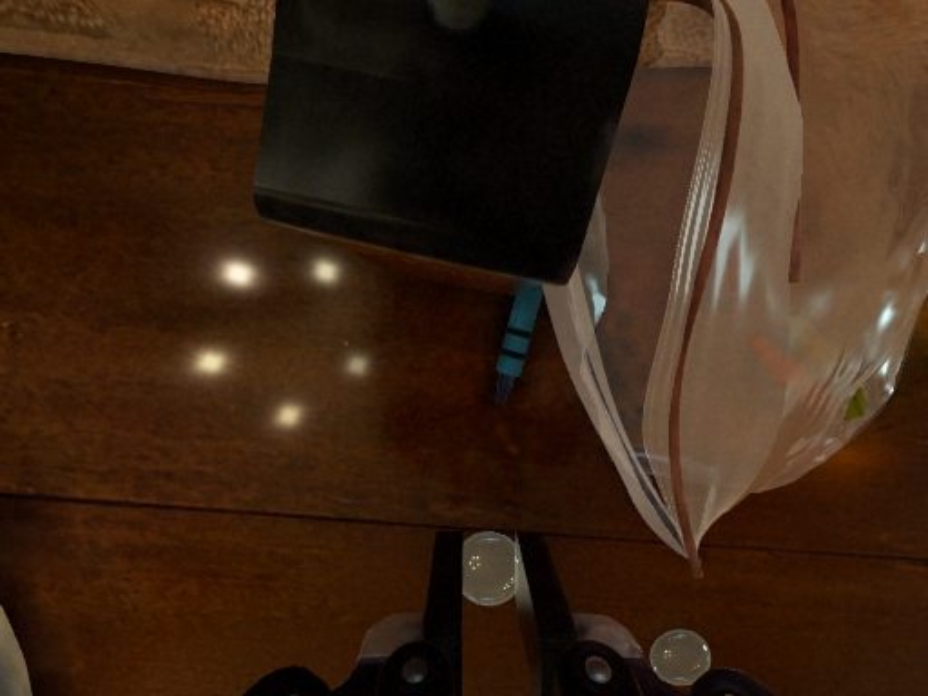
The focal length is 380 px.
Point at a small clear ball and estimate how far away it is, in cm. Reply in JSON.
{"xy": [481, 571], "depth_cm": 9.9}
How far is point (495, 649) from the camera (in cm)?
13.6
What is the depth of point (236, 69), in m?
0.114
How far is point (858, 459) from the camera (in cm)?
12.8
